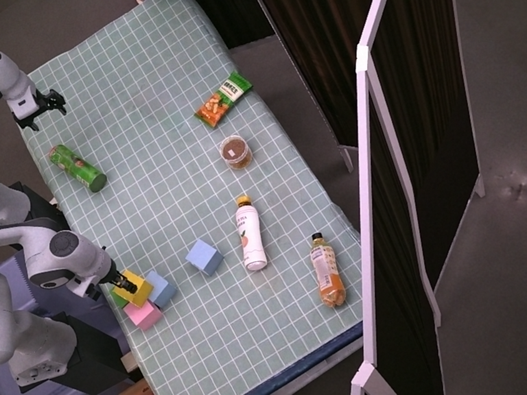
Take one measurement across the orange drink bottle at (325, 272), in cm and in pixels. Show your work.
Actual size: about 5.6 cm
Endpoints: (317, 275), (336, 269)
Size in pixels = sqrt((336 - 317)^2 + (275 - 269)^2) = 20 px
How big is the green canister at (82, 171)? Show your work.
Actual size: about 20.2 cm
Endpoints: (54, 150), (103, 187)
Size in pixels = sqrt((103 - 54)^2 + (187 - 150)^2) = 61 px
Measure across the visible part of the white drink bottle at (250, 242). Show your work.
Actual size: about 20.7 cm
Endpoints: (243, 201), (256, 269)
Size in pixels = sqrt((256 - 243)^2 + (269 - 201)^2) = 69 px
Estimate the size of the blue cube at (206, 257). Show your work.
Actual size: about 9.4 cm
Endpoints: (192, 248), (218, 266)
Size in pixels = sqrt((218 - 192)^2 + (266 - 248)^2) = 32 px
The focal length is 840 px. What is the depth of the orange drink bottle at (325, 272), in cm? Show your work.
Distance = focal length * actual size / size in pixels = 840 * 5.6 / 20 = 235.2 cm
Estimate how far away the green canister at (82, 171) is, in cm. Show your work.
Distance = focal length * actual size / size in pixels = 840 * 20.2 / 61 = 278.2 cm
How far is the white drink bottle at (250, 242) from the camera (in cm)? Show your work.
Distance = focal length * actual size / size in pixels = 840 * 20.7 / 69 = 252.0 cm
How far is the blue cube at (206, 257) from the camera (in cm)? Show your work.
Distance = focal length * actual size / size in pixels = 840 * 9.4 / 32 = 246.8 cm
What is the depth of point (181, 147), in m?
2.632
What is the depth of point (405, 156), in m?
1.836
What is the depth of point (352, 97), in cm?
264.1
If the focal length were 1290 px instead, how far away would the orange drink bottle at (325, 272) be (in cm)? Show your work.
Distance = focal length * actual size / size in pixels = 1290 * 5.6 / 20 = 361.2 cm
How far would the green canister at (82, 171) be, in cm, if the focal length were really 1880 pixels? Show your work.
Distance = focal length * actual size / size in pixels = 1880 * 20.2 / 61 = 622.6 cm
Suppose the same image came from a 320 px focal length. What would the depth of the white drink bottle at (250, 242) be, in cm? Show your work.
Distance = focal length * actual size / size in pixels = 320 * 20.7 / 69 = 96.0 cm
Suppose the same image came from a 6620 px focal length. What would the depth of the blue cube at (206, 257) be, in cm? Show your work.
Distance = focal length * actual size / size in pixels = 6620 * 9.4 / 32 = 1944.6 cm
